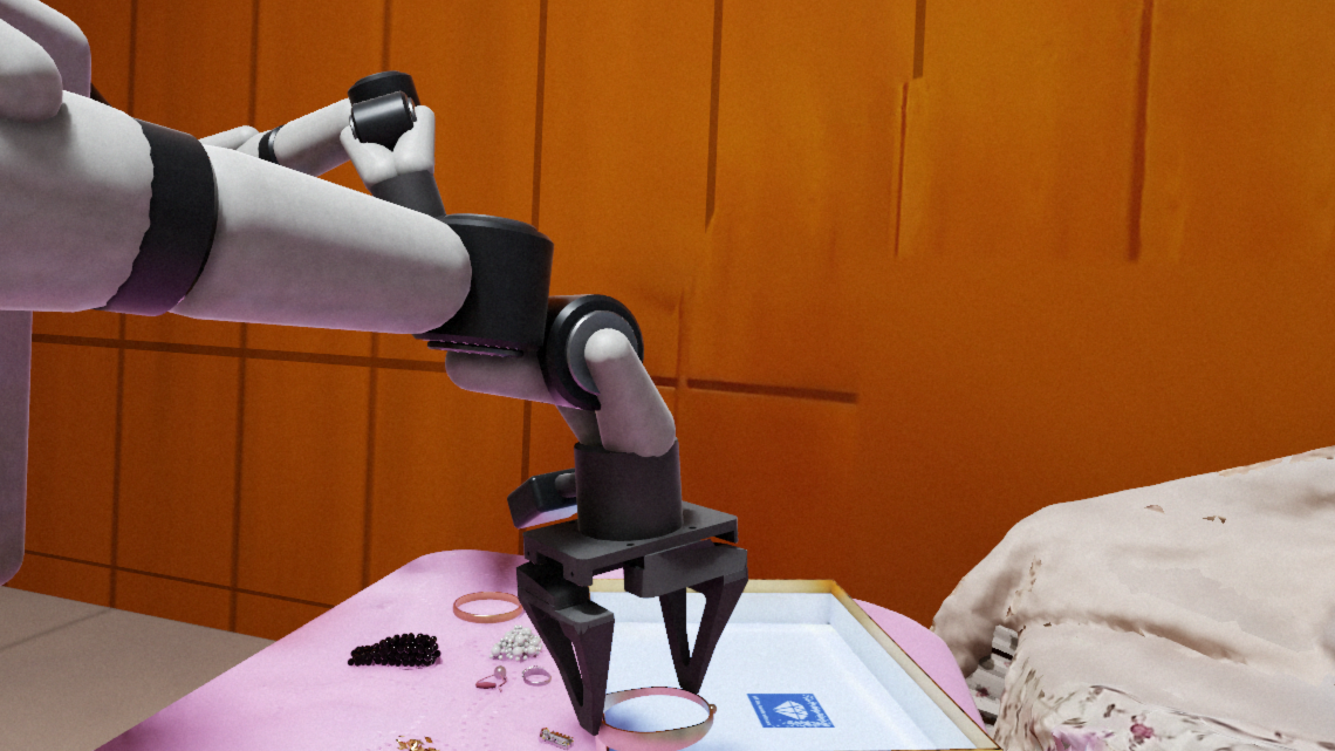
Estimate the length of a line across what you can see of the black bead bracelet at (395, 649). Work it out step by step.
Actual span: about 7.3 cm
Edge pixels: (353, 649), (440, 650)
Span in the image = sqrt((440 - 353)^2 + (650 - 649)^2) = 87 px
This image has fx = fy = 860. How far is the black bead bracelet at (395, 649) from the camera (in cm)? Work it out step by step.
Depth = focal length * actual span / span in the image = 860 * 7.3 / 87 = 72.2 cm
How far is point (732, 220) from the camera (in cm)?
176.8
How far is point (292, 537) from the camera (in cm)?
210.9
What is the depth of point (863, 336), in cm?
168.5
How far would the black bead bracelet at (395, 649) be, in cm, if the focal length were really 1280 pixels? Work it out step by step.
Depth = focal length * actual span / span in the image = 1280 * 7.3 / 87 = 107.4 cm
